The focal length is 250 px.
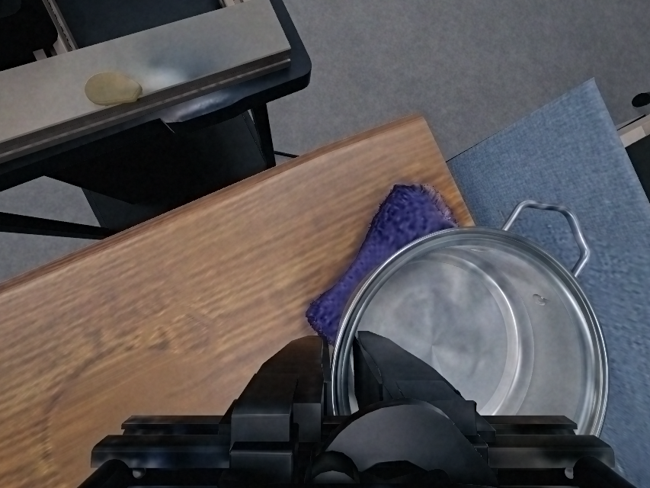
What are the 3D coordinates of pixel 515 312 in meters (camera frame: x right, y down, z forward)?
(0.088, 0.031, 0.114)

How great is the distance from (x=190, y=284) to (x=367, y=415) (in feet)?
0.466

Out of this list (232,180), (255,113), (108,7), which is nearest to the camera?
(108,7)

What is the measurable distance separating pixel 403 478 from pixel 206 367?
144mm

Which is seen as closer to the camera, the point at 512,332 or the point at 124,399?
the point at 512,332

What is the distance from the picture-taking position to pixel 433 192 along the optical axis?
0.510 feet

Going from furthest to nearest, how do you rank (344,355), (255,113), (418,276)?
(255,113) > (418,276) > (344,355)

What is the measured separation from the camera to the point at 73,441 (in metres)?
0.138

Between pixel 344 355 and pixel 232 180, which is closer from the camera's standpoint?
pixel 344 355

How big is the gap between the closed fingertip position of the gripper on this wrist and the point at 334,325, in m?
0.044

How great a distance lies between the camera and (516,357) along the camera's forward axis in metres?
0.114

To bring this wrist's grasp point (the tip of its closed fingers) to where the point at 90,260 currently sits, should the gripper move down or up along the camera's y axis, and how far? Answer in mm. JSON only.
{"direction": "up", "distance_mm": 36}

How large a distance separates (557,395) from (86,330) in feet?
0.760

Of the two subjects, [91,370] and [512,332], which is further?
[91,370]

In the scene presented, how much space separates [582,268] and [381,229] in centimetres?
8.4

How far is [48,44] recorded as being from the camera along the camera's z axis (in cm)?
16.2

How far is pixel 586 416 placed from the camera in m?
0.087

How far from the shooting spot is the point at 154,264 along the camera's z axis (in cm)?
14.8

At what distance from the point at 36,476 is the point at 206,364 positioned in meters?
0.101

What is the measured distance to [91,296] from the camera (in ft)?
0.468

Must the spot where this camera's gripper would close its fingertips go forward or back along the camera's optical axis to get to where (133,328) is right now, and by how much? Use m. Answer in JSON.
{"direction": "forward", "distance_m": 0.051}

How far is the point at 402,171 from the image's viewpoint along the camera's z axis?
17.2 centimetres

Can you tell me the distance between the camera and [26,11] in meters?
0.143

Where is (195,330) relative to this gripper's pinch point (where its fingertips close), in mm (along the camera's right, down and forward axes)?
(-84, 6, 55)

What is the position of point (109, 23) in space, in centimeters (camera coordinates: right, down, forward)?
(-16.3, -16.8, 18.7)

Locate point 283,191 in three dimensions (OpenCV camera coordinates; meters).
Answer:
(-0.027, -0.035, 0.160)

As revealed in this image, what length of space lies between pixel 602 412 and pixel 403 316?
7.2 cm
